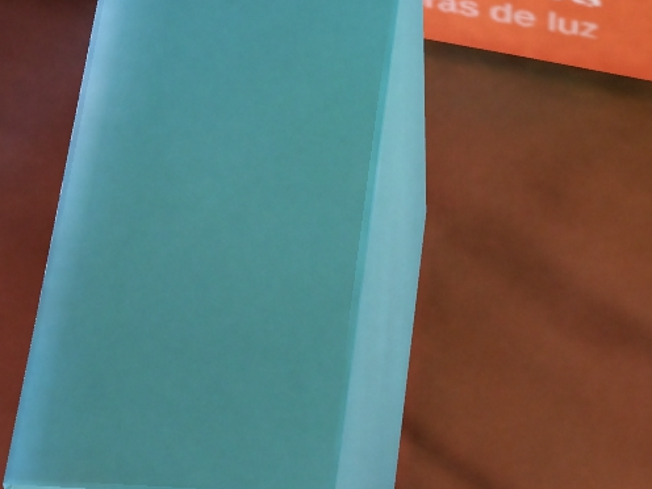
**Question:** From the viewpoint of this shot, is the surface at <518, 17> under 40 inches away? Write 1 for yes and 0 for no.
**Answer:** 1

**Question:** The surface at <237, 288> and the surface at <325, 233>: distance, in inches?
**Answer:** 0.6 inches

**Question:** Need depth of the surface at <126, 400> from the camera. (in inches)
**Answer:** 17.5 inches

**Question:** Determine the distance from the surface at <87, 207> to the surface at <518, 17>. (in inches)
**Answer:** 5.7 inches

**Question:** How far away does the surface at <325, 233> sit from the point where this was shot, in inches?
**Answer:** 18.1 inches

